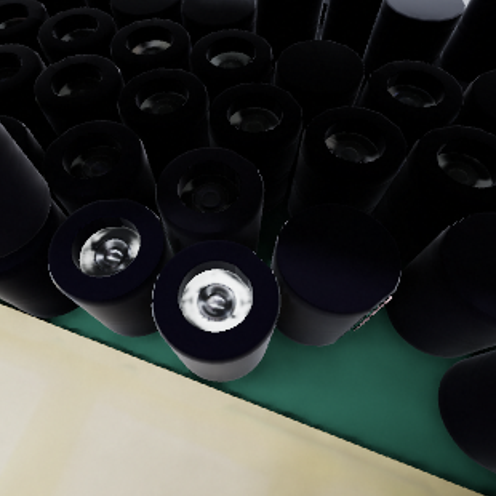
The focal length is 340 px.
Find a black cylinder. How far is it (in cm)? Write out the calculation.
Pixel: (325, 245)
Endpoints: (331, 203), (341, 335)
Size in the image = sqrt((341 - 331)**2 + (335 - 203)**2) = 132 px
Actual size ~ 10.3 cm
Depth = focal length * actual size / size in the image = 340 * 10.3 / 132 = 26.5 cm
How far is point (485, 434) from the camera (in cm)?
23.3
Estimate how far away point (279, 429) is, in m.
0.26
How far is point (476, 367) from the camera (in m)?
0.25
